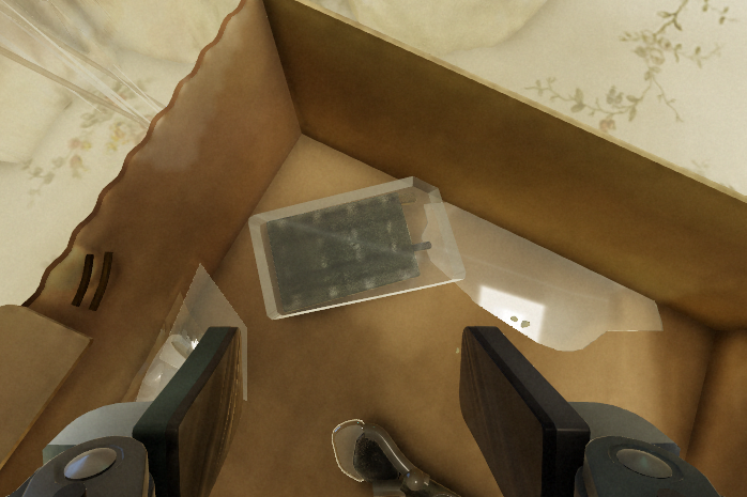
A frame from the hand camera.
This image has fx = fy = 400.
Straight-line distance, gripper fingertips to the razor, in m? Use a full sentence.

Measured at the fingertips, my distance to the razor is 0.100 m.

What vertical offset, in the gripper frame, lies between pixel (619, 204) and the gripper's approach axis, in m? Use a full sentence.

To bring the jaws onto pixel (619, 204) vertically in the wrist view, the gripper should travel 0.032 m up.

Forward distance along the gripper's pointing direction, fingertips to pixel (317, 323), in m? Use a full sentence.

The approach-axis offset between the TCP and pixel (317, 323) is 0.090 m.

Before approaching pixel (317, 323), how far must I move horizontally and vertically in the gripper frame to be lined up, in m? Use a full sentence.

The alignment correction needed for pixel (317, 323) in the tool frame is 0.012 m left and 0.030 m down.

